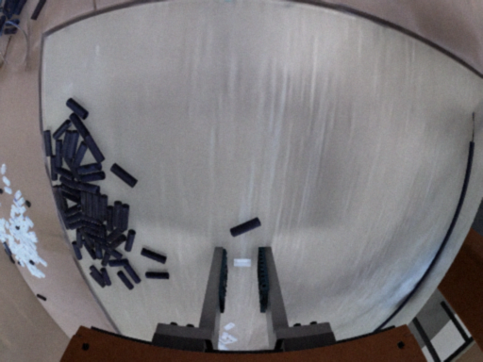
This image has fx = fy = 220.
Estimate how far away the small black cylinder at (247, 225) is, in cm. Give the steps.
Real size ≈ 2.1 cm
Opposite edges: (231, 233), (260, 220)
Apparent size = √((260 - 231)² + (233 - 220)²) = 32 px
Depth = focal length · real size / apparent size = 220 · 2.1 / 32 = 14.4 cm
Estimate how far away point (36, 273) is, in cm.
17.9
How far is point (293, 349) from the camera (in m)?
0.071
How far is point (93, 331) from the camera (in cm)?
6.7
